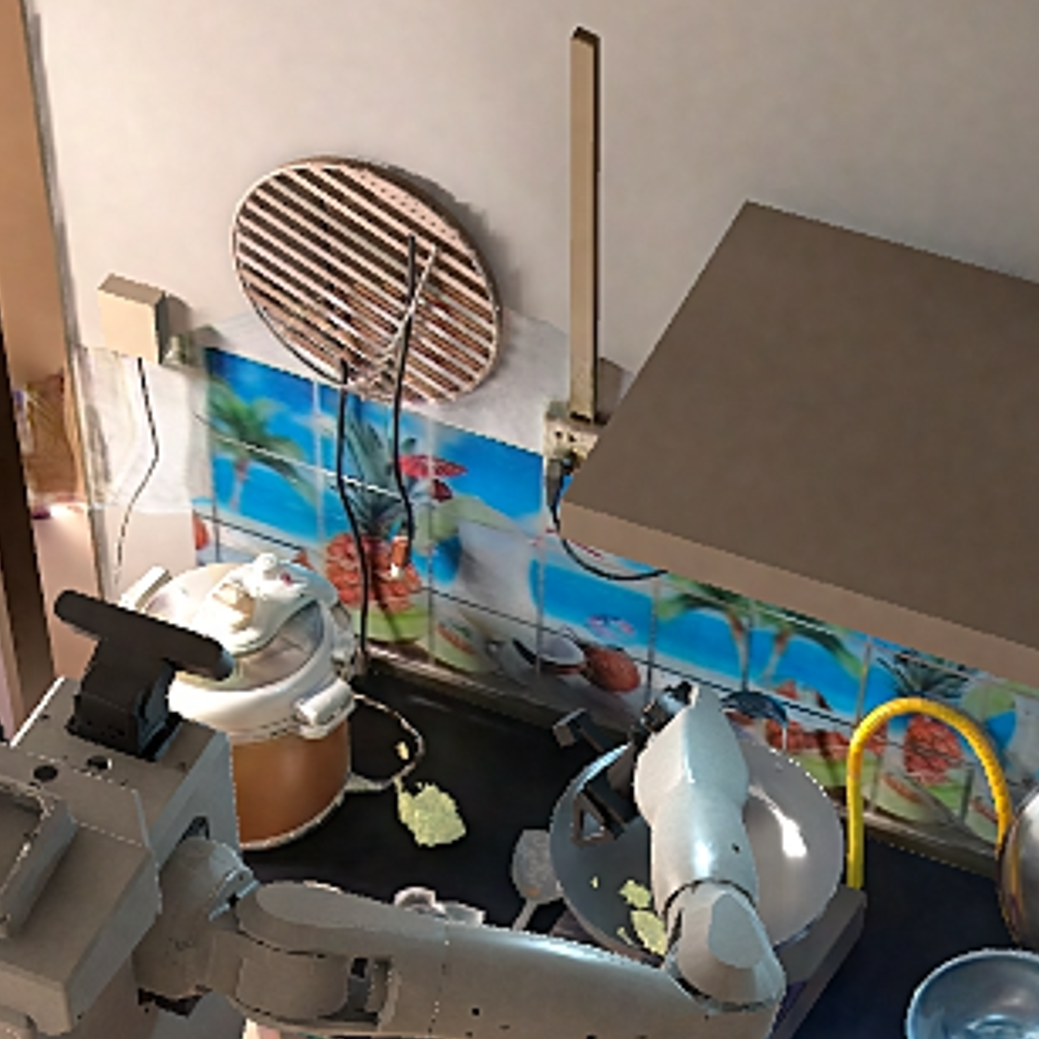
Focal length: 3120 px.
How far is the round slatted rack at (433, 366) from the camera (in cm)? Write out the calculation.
Actual size ≈ 33.7 cm
Edges: (263, 175), (471, 384)
Size in the image = √((471 − 263)² + (384 − 175)²) = 295 px
Depth = focal length × actual size ÷ size in the image = 3120 × 33.7 ÷ 295 = 356.4 cm
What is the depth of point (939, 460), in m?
3.02
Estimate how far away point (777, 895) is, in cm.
363.5
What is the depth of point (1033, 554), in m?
2.94
